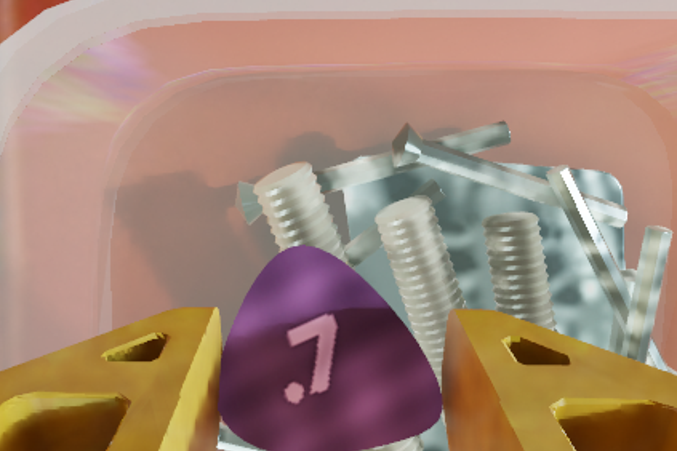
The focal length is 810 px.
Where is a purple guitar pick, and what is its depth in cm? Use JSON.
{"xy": [293, 351], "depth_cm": 9.6}
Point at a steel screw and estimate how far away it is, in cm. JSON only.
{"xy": [557, 175], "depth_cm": 12.0}
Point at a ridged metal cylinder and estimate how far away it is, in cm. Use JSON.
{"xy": [504, 237], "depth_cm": 12.1}
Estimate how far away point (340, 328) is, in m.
0.096
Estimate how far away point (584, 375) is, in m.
0.075
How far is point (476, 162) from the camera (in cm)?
12.2
